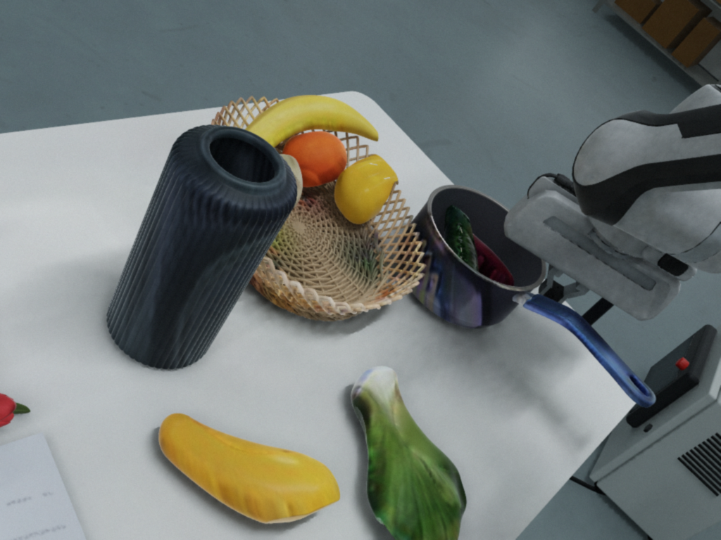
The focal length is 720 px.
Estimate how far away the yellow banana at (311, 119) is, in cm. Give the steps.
Actual size: about 13.7 cm
Edges: (250, 123), (363, 116)
Apparent size = sqrt((363 - 250)^2 + (123 - 116)^2) = 113 px
Depth = focal length * actual size / apparent size = 720 * 13.7 / 113 = 87.3 cm
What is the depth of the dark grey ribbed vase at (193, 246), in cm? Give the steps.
Actual size: about 9.2 cm
Edges: (140, 225), (254, 271)
Apparent size = sqrt((254 - 140)^2 + (271 - 225)^2) = 123 px
Depth = focal length * actual size / apparent size = 720 * 9.2 / 123 = 53.9 cm
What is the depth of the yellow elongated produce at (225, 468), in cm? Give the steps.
Actual size: about 13.7 cm
Edges: (160, 447), (332, 504)
Apparent size = sqrt((332 - 160)^2 + (504 - 447)^2) = 181 px
Depth = focal length * actual size / apparent size = 720 * 13.7 / 181 = 54.5 cm
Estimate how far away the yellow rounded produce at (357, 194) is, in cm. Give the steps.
Actual size: about 8.1 cm
Edges: (340, 212), (388, 164)
Apparent size = sqrt((388 - 340)^2 + (212 - 164)^2) = 68 px
Depth = focal length * actual size / apparent size = 720 * 8.1 / 68 = 85.8 cm
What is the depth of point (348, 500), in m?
0.620
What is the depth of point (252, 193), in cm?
49.9
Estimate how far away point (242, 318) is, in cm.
69.7
